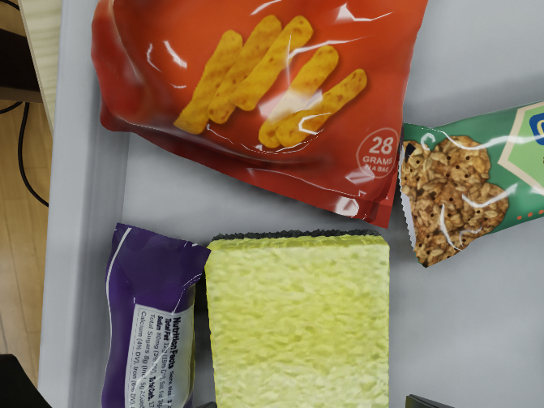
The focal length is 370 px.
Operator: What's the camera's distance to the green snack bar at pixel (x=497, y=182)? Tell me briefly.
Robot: Somewhere near 122 millimeters.
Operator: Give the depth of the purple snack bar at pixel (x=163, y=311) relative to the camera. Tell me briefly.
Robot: 136 millimeters or so.
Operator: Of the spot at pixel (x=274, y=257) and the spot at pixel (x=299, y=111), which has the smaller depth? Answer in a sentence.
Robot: That's the spot at pixel (x=299, y=111).
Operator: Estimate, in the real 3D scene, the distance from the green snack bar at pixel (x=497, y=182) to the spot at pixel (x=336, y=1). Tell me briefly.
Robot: Around 83 millimeters, point to point.
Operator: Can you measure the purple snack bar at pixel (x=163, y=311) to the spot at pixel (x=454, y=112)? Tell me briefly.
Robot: 135 millimeters
